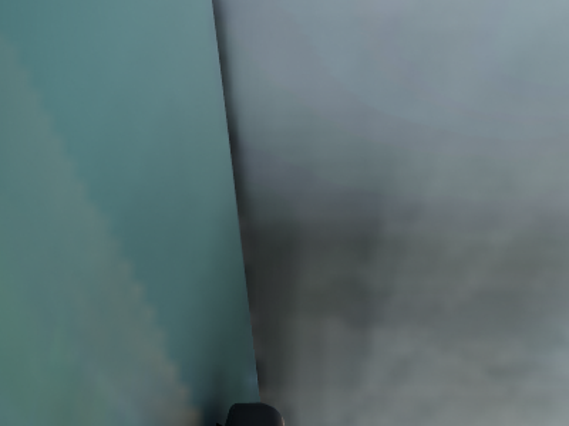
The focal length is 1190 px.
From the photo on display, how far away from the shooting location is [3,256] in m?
0.035

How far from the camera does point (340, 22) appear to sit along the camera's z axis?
8.9 centimetres

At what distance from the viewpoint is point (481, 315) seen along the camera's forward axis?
0.386 ft

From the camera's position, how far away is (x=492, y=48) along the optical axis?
0.290 ft

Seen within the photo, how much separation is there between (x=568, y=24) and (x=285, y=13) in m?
0.021

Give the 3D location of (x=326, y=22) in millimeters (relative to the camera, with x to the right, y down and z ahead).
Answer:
(3, -14, 90)

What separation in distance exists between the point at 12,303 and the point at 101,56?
1.3cm

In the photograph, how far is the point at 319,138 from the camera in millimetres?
101

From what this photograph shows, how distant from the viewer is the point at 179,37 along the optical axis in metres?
0.063

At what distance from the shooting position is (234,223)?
8.9 cm

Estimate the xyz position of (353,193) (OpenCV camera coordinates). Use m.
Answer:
(0.006, -0.002, 0.106)

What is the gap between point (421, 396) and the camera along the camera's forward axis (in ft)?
0.437

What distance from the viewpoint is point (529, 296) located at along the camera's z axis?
113 mm

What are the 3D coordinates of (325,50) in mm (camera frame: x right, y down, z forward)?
(3, -13, 92)
